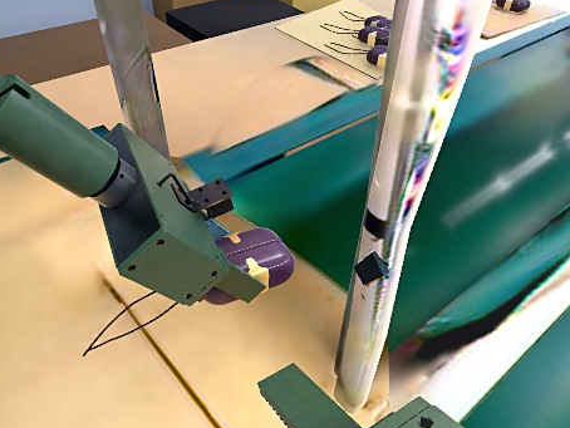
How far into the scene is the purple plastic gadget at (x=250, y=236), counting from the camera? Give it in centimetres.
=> Approximately 46.7 centimeters.
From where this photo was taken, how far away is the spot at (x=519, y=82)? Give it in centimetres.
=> Approximately 113.5 centimeters.
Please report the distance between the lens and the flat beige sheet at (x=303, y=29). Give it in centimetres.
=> Approximately 132.8 centimeters.
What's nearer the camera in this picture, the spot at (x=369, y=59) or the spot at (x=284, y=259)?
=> The spot at (x=284, y=259).
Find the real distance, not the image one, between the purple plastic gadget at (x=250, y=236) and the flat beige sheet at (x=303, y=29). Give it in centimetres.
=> Approximately 103.5 centimeters.
